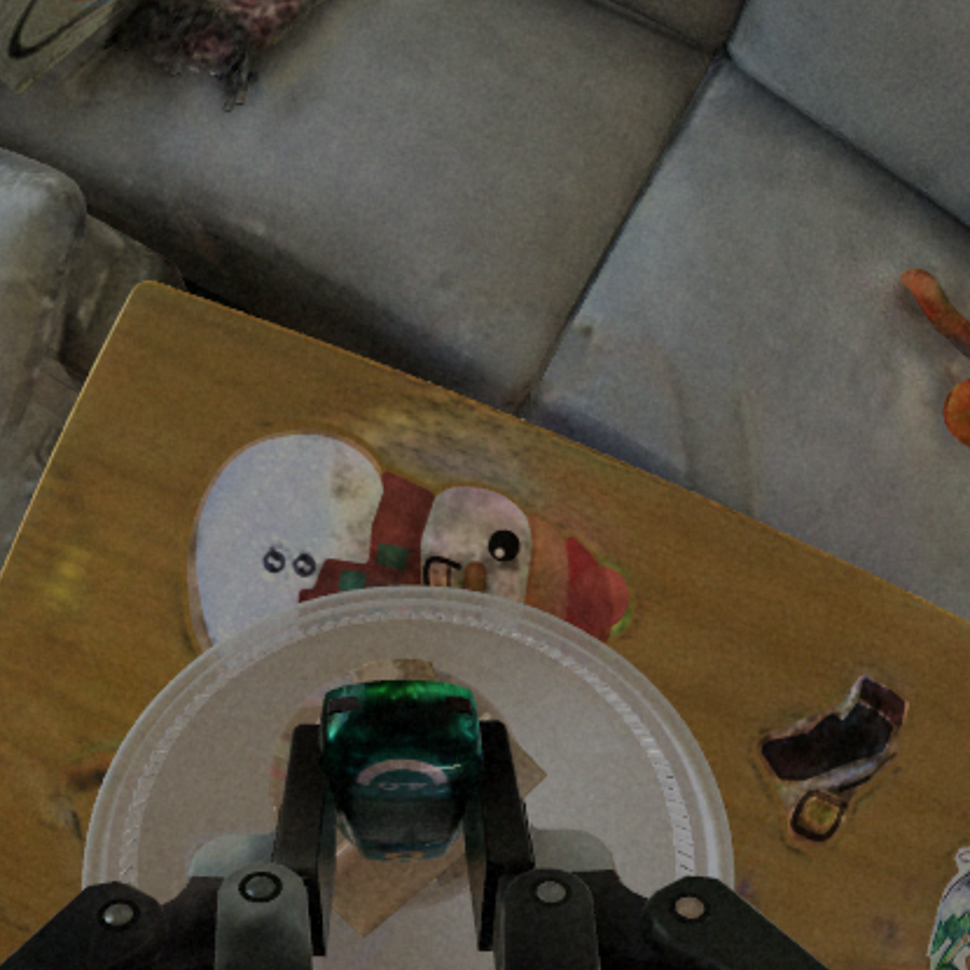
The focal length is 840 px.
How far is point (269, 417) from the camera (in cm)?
28.9
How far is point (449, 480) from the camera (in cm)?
28.5
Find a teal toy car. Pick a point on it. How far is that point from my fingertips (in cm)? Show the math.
Where the fingertips would meet: pixel (401, 765), depth ≈ 14.9 cm
Teal toy car: pixel (377, 777), depth ≈ 12.5 cm
Ahead = object depth − fingertip depth = 12.5 − 14.9 = -2.4 cm
Right of the fingertips ≈ -0.4 cm
Down from the fingertips ≈ -0.5 cm
Straight-line distance = √(ahead² + right² + down²) = √((-2.4)² + (-0.4)² + (-0.5)²) = 2.5 cm
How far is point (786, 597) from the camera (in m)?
0.279
